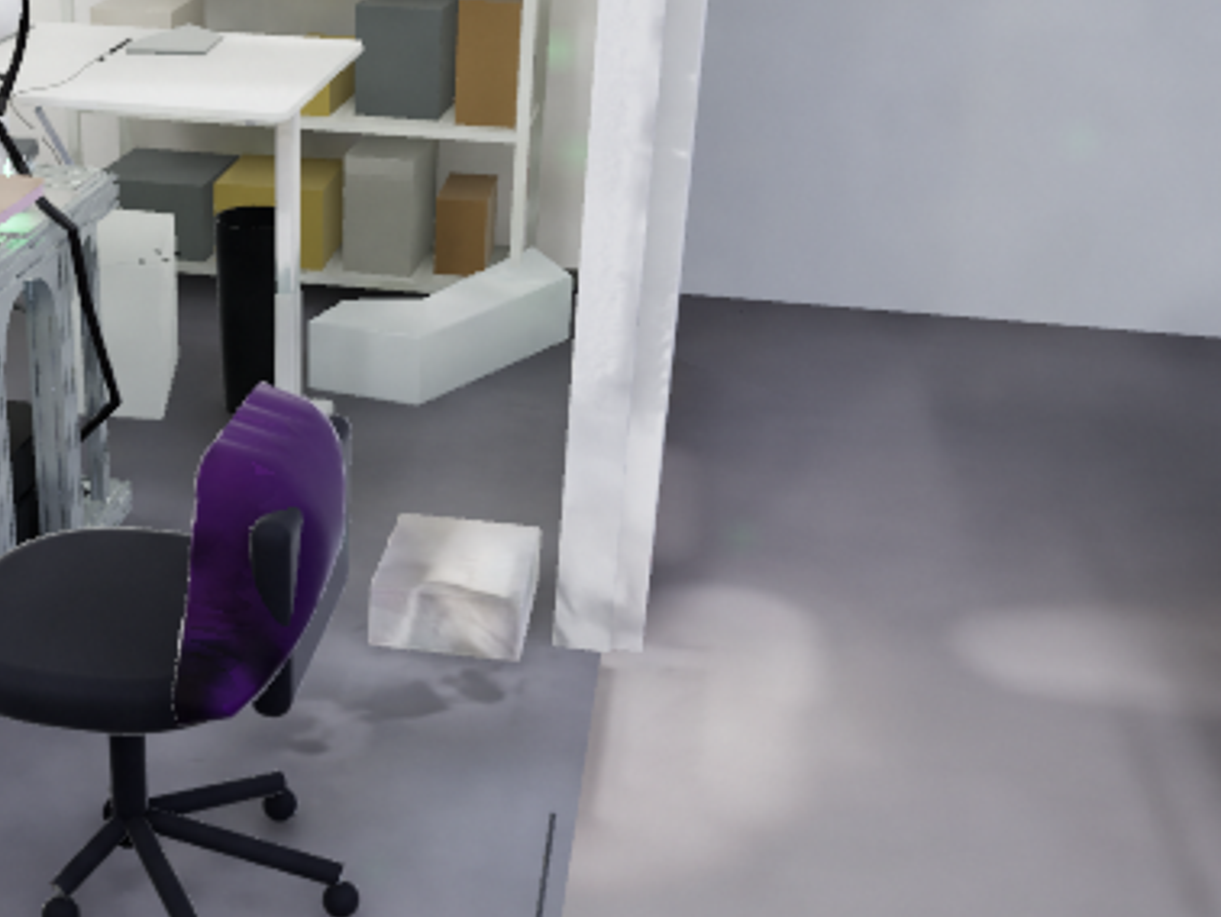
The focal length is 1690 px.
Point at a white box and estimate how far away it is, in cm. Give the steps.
Position in the image: (482, 586)
Edge pixels: (375, 577), (532, 595)
Span in pixels = √((532 − 375)² + (595 − 577)²) = 158 px
Actual span ≈ 27.8 cm
Depth = focal length × actual span / span in pixels = 1690 × 27.8 / 158 = 297.4 cm
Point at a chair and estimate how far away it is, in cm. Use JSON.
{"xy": [50, 595], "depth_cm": 220.5}
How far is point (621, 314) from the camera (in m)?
2.74
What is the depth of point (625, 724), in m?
2.78
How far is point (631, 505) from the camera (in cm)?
287.9
